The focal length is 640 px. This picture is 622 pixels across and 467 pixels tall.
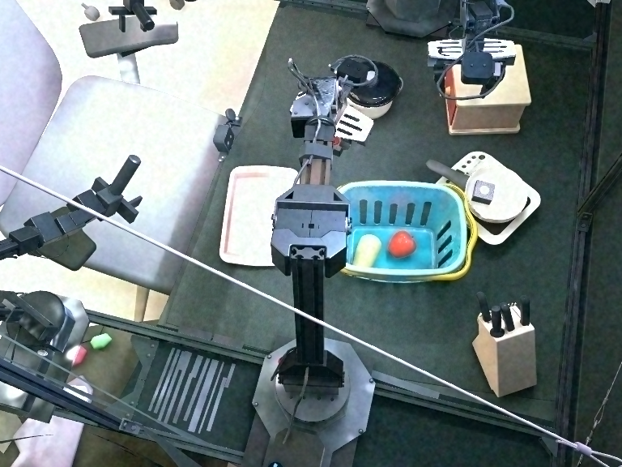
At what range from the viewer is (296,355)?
987 millimetres

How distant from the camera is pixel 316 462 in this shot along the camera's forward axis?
1.04 metres

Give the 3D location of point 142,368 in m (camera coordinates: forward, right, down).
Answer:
(1.195, -0.314, 0.251)

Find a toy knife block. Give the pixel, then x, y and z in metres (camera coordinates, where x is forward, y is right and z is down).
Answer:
(498, 364), at (1.083, 0.316, 0.220)

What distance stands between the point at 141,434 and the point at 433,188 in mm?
684

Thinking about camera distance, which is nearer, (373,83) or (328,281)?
(328,281)

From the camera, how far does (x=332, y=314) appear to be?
122.5 cm

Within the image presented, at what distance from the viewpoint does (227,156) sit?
1380 mm

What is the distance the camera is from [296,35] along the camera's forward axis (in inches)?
59.44

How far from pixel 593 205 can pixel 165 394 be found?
87.5 cm

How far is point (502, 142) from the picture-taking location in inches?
53.83

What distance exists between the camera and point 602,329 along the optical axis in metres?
1.06

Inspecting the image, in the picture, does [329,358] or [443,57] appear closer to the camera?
[329,358]

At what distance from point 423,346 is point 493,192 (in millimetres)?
330

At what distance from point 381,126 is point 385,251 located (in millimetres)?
297

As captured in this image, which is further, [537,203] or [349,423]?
[537,203]

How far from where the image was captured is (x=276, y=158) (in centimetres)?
137.3

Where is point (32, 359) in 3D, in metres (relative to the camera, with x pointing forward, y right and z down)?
(1.153, -0.499, 0.226)

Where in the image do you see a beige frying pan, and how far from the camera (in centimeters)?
(511, 202), 126.5 centimeters
